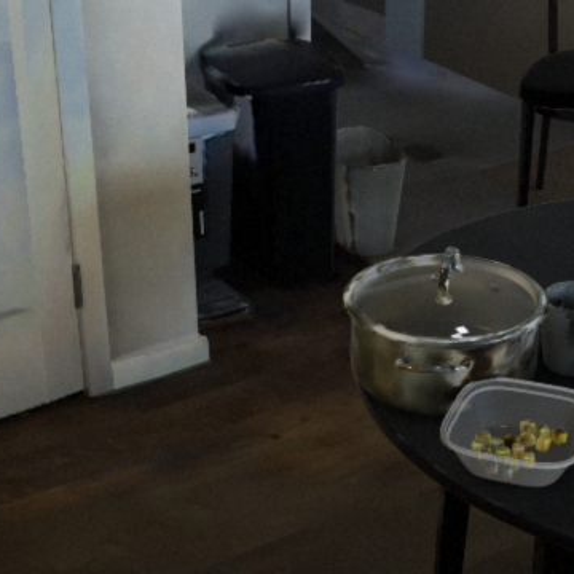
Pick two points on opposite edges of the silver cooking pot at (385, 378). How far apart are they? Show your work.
Physical size ≈ 23.5 cm
Edge pixels: (352, 365), (537, 352)
Size in the image = √((537 − 352)² + (365 − 352)²) = 185 px
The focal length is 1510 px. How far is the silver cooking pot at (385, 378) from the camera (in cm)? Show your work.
Distance from the camera = focal length × physical size ÷ size in the image = 1510 × 23.5 ÷ 185 = 191.8 cm
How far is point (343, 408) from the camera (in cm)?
335.6
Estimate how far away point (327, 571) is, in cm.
282.3
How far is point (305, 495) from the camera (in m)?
3.05
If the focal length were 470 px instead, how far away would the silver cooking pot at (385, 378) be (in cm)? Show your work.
Distance from the camera = focal length × physical size ÷ size in the image = 470 × 23.5 ÷ 185 = 59.7 cm
